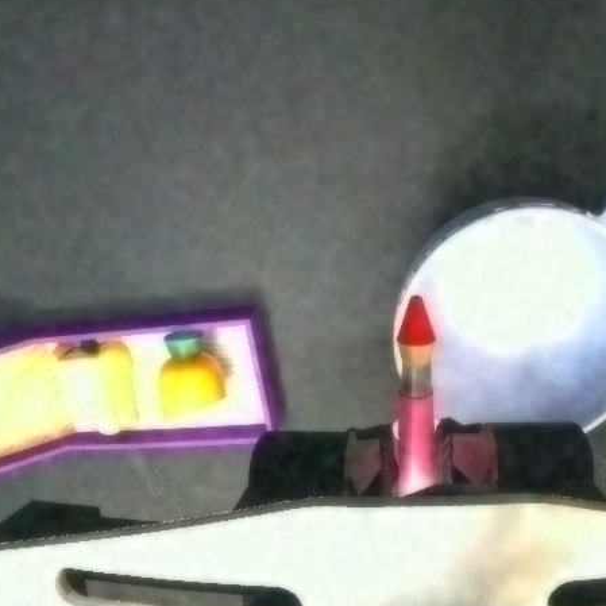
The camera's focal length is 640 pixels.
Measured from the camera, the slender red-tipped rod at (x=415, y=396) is 17.5cm away.
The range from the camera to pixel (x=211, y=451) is 37.3cm.
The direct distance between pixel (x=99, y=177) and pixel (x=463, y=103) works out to 18.4cm.
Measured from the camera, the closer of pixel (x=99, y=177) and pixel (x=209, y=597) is pixel (x=99, y=177).
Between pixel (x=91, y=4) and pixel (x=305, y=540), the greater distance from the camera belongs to pixel (x=91, y=4).
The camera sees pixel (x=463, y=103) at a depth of 28.1cm.
